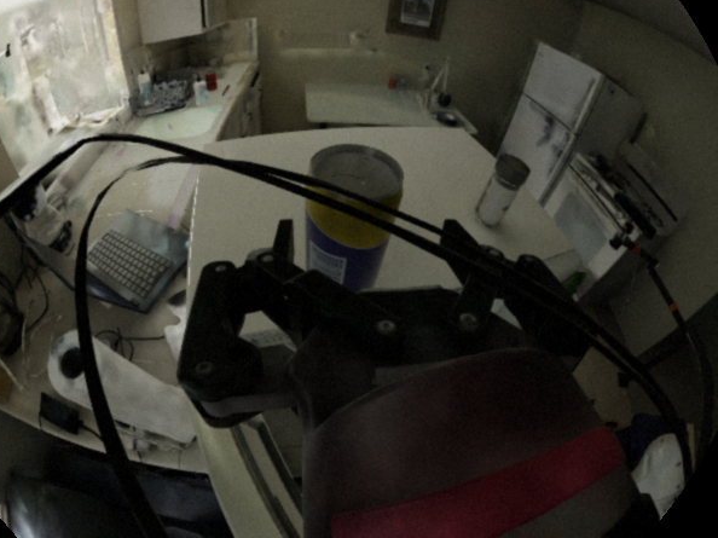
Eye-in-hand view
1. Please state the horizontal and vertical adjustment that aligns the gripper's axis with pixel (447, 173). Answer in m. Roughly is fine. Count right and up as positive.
0.18, -0.04
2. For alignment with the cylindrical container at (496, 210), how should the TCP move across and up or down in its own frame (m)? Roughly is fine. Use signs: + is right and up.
0.19, -0.05
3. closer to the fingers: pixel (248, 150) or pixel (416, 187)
pixel (416, 187)
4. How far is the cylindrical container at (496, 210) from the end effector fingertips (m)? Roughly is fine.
0.24
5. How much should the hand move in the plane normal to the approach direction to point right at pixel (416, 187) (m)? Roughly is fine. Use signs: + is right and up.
0.11, -0.05
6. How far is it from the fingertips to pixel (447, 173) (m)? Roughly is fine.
0.32
